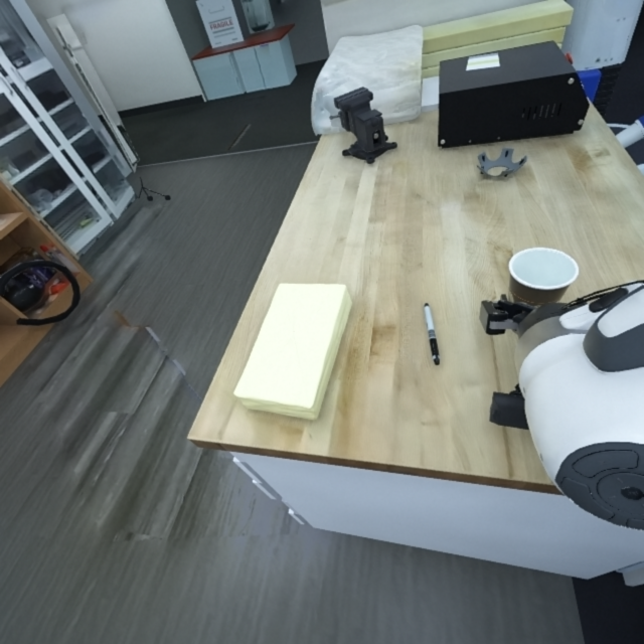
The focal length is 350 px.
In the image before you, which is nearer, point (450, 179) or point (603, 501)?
point (603, 501)

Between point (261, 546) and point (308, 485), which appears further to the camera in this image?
point (261, 546)

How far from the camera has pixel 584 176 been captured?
31.40 inches

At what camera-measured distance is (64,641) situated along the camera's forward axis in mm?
1192

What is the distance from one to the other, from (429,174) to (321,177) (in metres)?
0.313

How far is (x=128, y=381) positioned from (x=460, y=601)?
1762 millimetres

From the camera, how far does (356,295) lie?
2.314ft

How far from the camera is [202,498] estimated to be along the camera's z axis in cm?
140.9

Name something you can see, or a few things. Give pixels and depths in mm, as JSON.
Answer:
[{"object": "black box", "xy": [468, 108], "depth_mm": 915}, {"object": "dark grey ring bracket", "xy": [488, 163], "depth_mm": 898}, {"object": "black vise", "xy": [362, 126], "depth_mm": 996}, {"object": "pale yellow foam block", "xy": [315, 331], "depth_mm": 595}]

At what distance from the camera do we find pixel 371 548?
3.866 ft

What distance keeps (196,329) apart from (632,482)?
6.803ft

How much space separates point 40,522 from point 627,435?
202.6 cm

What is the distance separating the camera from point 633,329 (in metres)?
0.219

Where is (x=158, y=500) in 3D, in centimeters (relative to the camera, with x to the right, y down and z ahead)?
(-66.6, 72.8, 144.2)

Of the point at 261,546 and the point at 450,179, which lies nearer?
the point at 450,179

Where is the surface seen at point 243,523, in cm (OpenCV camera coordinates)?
(-29.4, 75.0, 131.5)

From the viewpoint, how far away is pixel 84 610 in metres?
1.241

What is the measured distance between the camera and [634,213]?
68.9cm
